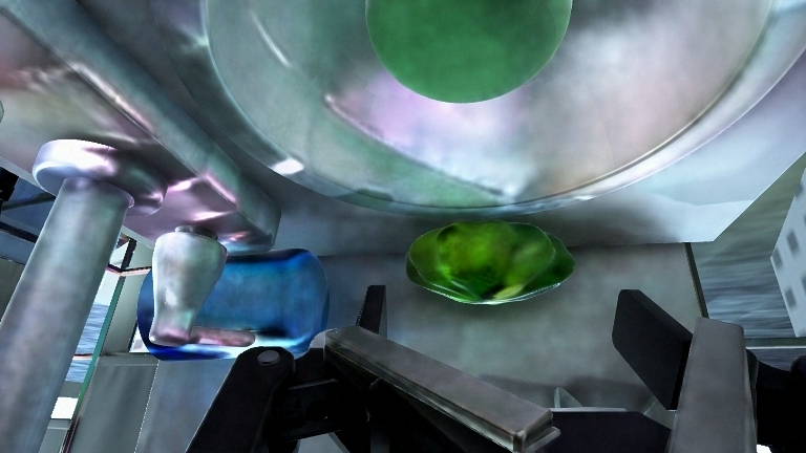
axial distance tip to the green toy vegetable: 1.9cm
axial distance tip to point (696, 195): 2.3cm
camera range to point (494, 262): 18.4cm
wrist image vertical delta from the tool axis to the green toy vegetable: 0.3cm up
